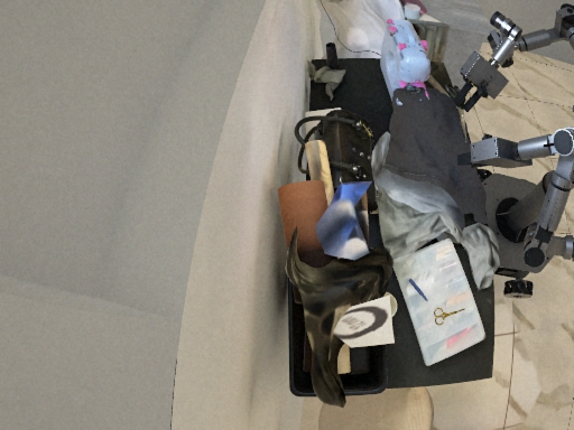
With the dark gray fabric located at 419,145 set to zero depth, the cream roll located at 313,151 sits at -7.5 inches.
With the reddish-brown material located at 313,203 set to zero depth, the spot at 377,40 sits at 22.0 inches.
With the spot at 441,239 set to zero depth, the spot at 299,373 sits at -5.1 inches.
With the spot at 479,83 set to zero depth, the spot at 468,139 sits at 6.9 inches.
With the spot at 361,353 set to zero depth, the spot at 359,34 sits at 21.7 inches.
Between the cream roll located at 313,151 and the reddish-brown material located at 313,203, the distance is 4.9 inches.
